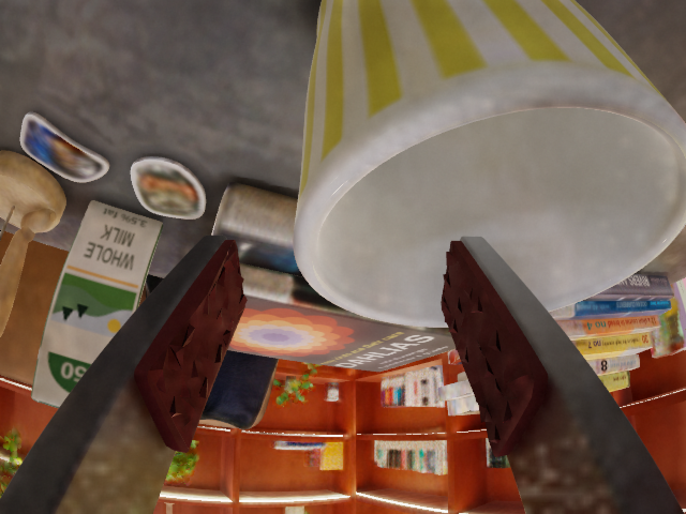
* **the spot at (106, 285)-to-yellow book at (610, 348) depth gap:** 11 centimeters
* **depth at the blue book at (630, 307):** 28 centimeters
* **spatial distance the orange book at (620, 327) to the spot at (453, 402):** 22 centimeters
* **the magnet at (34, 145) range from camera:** 13 centimeters
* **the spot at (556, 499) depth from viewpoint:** 3 centimeters
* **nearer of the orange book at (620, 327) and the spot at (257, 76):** The spot at (257, 76)
